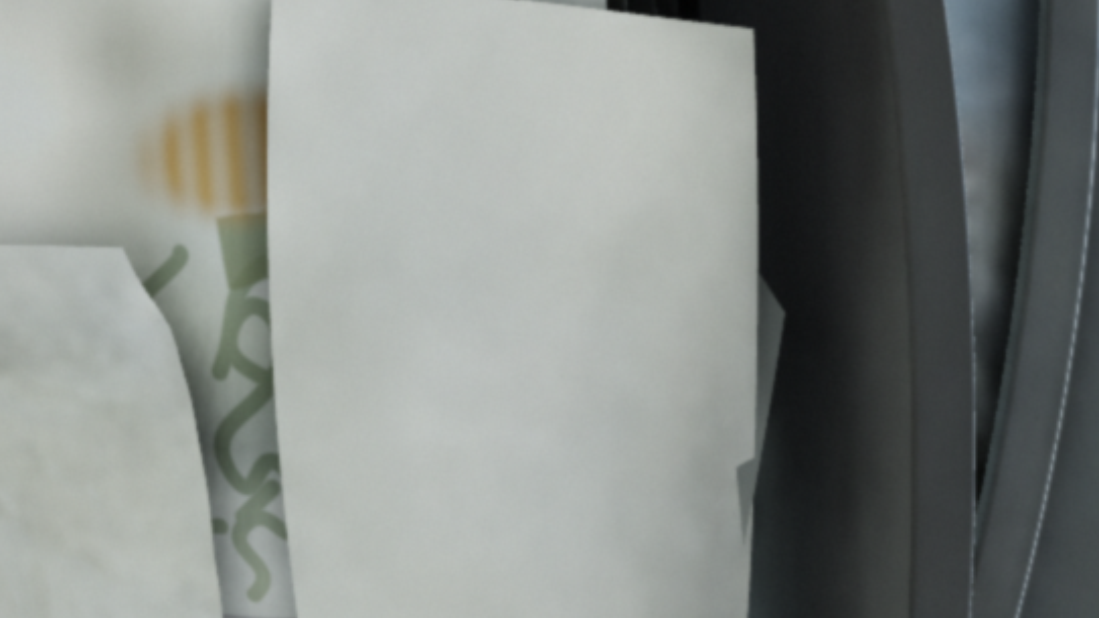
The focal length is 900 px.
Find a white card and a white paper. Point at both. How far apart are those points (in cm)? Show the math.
White card: pixel (442, 215), depth ≈ 14.3 cm
White paper: pixel (126, 592), depth ≈ 14.6 cm
Difference across the image ≈ 9.7 cm
Depth difference = 14.6 - 14.3 = 0.3 cm
Distance = √(difference across the image² + depth difference²) = √(9.7² + 0.3²) = 9.7 cm
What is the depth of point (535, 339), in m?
0.146
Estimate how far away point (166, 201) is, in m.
0.151
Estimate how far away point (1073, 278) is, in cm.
20.8
